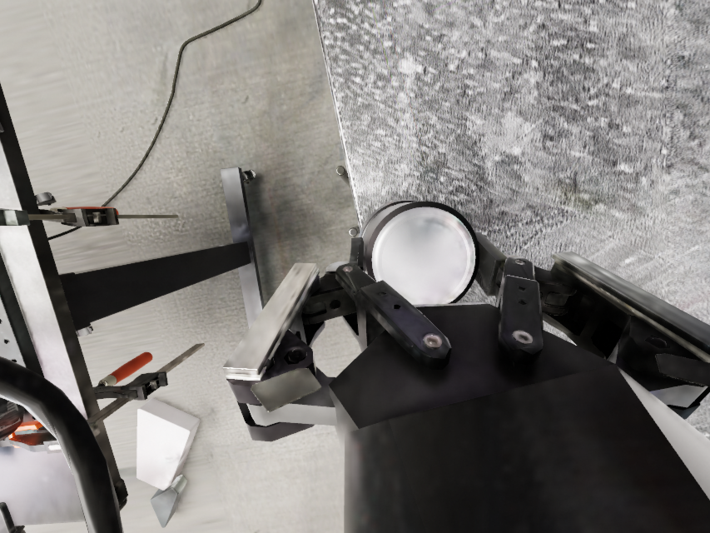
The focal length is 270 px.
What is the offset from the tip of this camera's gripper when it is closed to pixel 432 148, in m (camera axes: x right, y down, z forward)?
(0.023, -0.078, 0.035)

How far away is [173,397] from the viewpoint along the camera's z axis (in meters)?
1.284

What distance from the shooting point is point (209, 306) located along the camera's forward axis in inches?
46.76

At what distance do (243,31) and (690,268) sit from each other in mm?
1317

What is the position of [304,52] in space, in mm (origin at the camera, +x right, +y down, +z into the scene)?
(-172, -763, 978)

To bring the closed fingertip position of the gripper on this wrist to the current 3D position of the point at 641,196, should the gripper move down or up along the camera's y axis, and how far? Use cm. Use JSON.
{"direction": "up", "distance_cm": 4.3}

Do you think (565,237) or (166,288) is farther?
(166,288)

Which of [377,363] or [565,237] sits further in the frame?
[565,237]

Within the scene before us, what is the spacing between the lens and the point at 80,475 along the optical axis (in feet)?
0.243

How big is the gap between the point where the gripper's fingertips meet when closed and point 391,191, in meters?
0.065

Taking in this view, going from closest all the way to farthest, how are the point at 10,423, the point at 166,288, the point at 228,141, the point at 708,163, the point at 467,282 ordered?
the point at 467,282 < the point at 708,163 < the point at 10,423 < the point at 166,288 < the point at 228,141

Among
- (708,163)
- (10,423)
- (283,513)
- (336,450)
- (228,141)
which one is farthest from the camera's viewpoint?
(283,513)

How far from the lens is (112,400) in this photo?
4.293 feet

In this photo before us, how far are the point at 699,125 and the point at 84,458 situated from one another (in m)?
0.380

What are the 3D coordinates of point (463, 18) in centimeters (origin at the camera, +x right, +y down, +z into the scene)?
(7.9, -17.7, 18.8)

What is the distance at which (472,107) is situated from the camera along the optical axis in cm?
19.8

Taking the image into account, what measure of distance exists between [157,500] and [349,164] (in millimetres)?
1821

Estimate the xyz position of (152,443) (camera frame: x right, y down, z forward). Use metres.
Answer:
(-0.871, 0.770, 1.246)

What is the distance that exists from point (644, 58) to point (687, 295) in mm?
190

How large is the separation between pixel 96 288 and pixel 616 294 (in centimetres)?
66.6

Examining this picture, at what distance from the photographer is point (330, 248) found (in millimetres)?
1101

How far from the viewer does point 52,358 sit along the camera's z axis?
362 mm

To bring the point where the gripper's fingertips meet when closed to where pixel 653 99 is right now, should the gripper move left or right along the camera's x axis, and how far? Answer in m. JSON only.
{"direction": "right", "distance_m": 0.184}

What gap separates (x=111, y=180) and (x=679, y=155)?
1.528 meters

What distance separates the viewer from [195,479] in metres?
1.361

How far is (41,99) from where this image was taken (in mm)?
1083

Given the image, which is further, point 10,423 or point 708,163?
point 10,423
